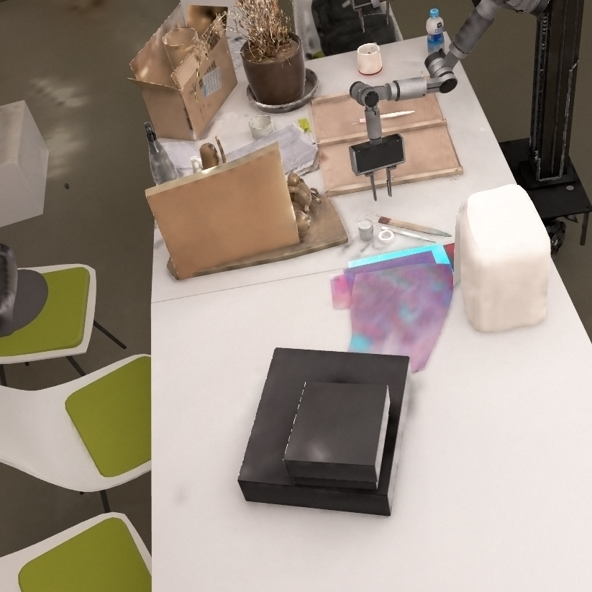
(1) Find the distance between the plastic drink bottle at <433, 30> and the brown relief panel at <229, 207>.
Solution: 1.18 metres
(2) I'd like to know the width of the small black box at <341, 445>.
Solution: 0.21 metres
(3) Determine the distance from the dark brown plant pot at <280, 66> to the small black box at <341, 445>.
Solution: 1.67 metres
